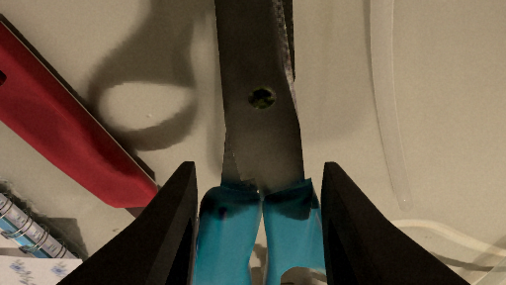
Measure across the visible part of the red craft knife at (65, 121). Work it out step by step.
Physical size ≈ 2.6 cm
Edge pixels: (36, 150), (82, 106)
Size in the image = √((82 - 36)² + (150 - 106)²) = 64 px
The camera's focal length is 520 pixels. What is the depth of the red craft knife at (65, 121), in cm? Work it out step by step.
Depth = focal length · physical size / size in the image = 520 · 2.6 / 64 = 21.1 cm
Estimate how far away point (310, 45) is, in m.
0.188
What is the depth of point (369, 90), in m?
0.202
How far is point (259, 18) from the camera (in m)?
0.102
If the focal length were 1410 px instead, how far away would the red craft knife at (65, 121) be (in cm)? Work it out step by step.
Depth = focal length · physical size / size in the image = 1410 · 2.6 / 64 = 57.3 cm
